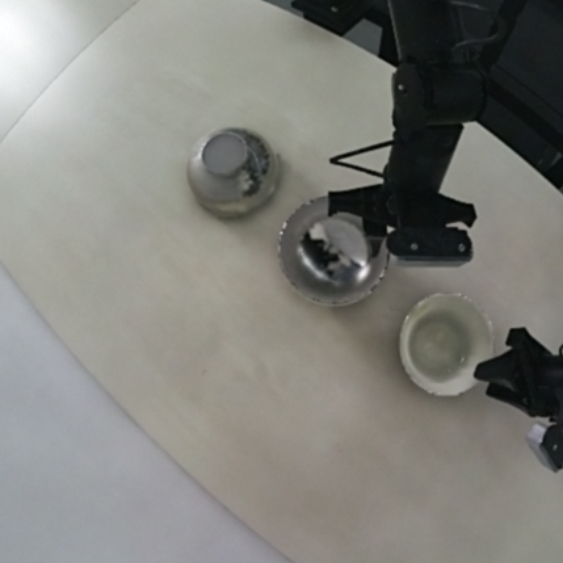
distance point (265,399) and the pale bowl at (438,335)
(in mm)
=> Roughly 250 mm.
How far is point (117,274) to point (131,378)? (in mm)
=> Roughly 159 mm.
How far does the camera sit from the pale bowl at (438,335)? (in mm)
=> Roughly 518 mm.
What's the depth of point (265,399) in this frame? (in mm)
=> Roughly 530 mm.
